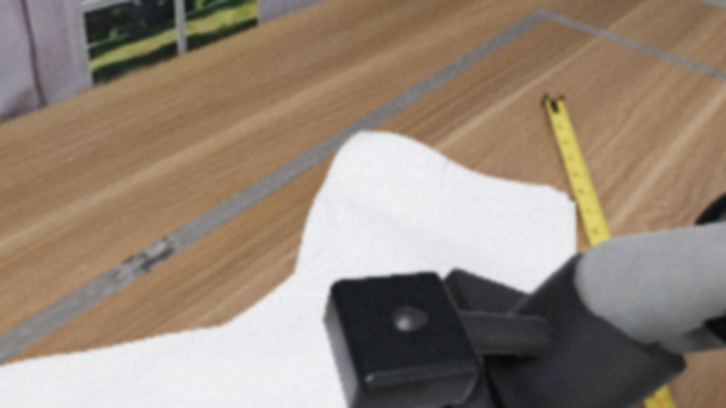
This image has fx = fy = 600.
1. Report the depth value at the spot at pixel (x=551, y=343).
0.229 meters
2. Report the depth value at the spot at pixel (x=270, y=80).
0.687 meters
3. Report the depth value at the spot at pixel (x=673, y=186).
0.572 meters
